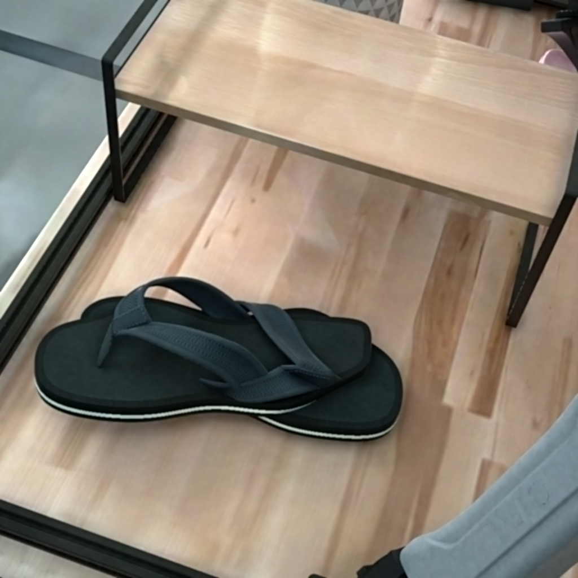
Query: I want to know how far the point at x=11, y=114 is from the wooden shelf seen at x=390, y=80. Reply in plain English.
Result: Just about 152.6 cm.
Query: Range to the wooden shelf seen at x=390, y=80? Reply in plain English.
Result: I'd estimate 86.2 cm.
Query: From the camera's point of view, is the point at x=118, y=409 or the point at x=99, y=65 farther away? Reply in plain English.
Result: The point at x=99, y=65 is the more distant one.
Query: Range to the point at x=5, y=161? Reply in plain English.
Result: Looks like 209.3 cm.
Query: What distance is the point at x=135, y=135 from the camera at? Reply in plain English.
Result: Close to 97.5 cm.
Query: So how much further back is the point at x=11, y=114 than the point at x=307, y=494, then? Reply in plain English.
Result: I'd say 142.1 cm.
Query: What's the camera depth reading for the point at x=436, y=344? Reply in plain English.
Result: Roughly 86.8 cm from the viewpoint.
Query: How far is the point at x=436, y=344 from the point at x=307, y=494? Reply in plain English.
Result: I'd say 19.4 cm.
